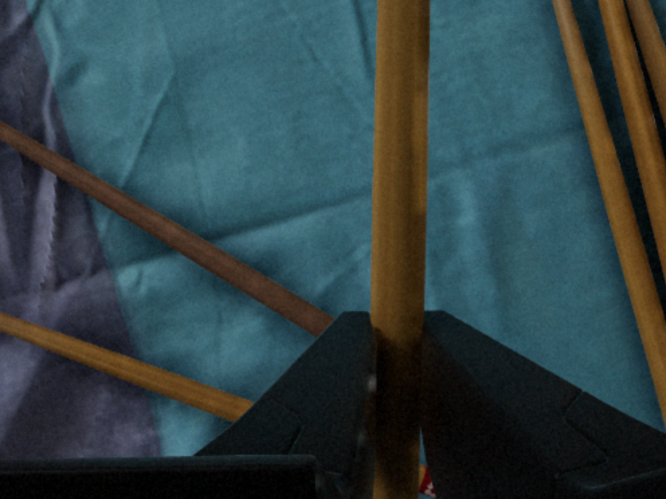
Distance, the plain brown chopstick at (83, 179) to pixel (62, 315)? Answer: 0.041 meters
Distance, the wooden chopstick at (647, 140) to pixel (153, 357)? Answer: 0.154 meters
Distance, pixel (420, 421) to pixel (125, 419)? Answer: 0.140 meters
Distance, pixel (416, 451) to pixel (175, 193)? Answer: 0.134 meters
